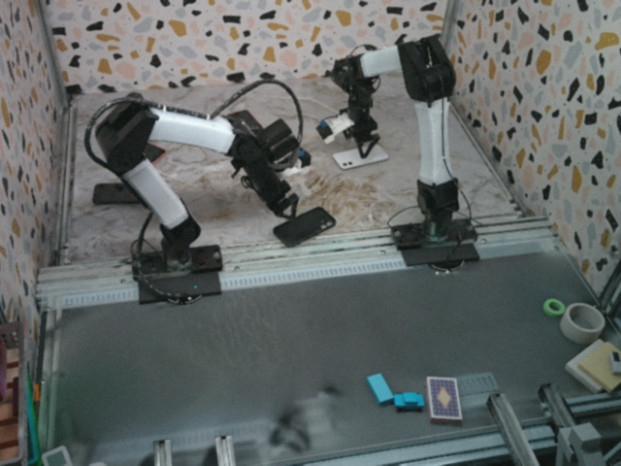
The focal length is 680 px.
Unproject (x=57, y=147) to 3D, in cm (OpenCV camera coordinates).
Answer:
(-72.0, -24.5, 191.1)

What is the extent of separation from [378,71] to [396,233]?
381 mm

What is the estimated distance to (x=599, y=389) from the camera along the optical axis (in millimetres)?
1346

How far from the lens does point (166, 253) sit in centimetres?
146.9

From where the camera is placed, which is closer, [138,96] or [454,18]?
[138,96]

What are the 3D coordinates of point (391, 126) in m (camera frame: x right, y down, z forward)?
(0.237, -0.311, 1.993)

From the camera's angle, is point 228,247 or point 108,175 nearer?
point 228,247

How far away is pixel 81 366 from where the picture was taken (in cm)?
133.4

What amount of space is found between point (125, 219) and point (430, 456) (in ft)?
2.943

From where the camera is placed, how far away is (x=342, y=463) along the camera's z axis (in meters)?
1.218

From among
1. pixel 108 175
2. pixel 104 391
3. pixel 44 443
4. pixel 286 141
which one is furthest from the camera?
pixel 108 175

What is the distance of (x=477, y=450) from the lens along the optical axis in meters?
1.262

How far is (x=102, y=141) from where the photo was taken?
123.4cm

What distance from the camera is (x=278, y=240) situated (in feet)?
5.337

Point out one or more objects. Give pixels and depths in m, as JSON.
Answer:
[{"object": "yellow flat box", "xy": [599, 369], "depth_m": 1.365}]

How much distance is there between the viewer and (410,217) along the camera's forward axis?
5.603ft

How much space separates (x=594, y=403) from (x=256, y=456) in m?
0.668

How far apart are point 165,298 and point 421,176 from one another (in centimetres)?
63.6
